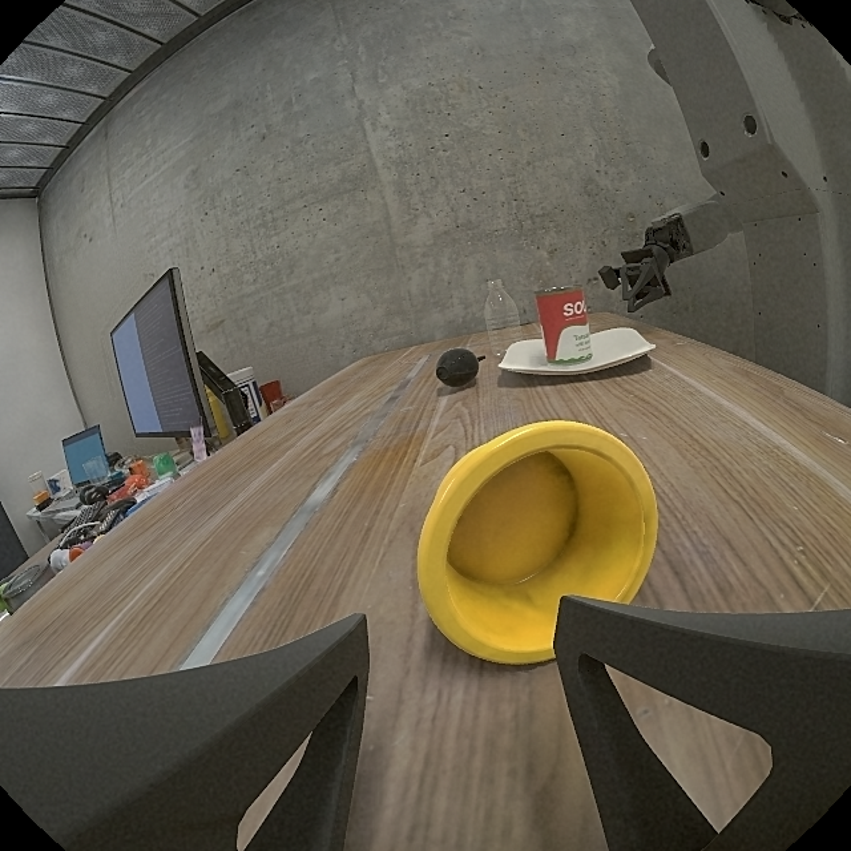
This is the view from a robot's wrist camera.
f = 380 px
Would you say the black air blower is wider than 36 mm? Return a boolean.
true

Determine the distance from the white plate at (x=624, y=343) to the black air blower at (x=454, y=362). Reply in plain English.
The black air blower at (x=454, y=362) lies at a distance from the white plate at (x=624, y=343) of about 261 mm.

